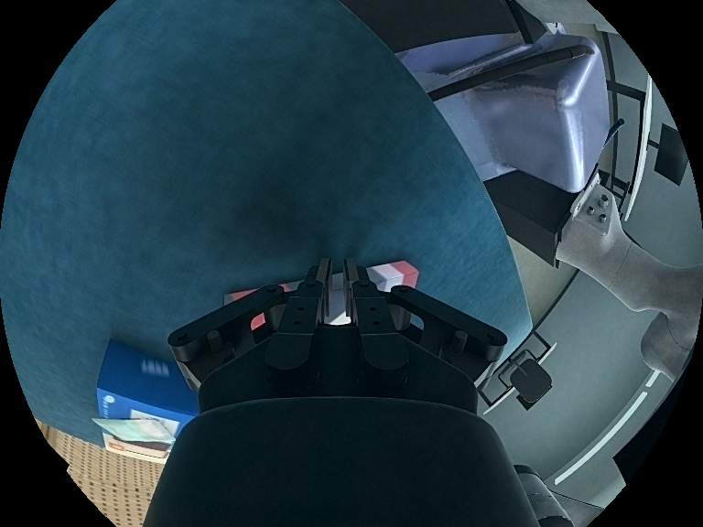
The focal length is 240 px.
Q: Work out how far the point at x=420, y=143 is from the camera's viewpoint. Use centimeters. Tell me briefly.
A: Around 14.7 centimeters.
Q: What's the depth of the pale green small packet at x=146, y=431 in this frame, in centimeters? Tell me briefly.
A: About 12.1 centimeters.
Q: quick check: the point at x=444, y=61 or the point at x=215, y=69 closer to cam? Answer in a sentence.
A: The point at x=215, y=69 is closer.
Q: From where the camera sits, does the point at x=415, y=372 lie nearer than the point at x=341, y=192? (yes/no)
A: yes
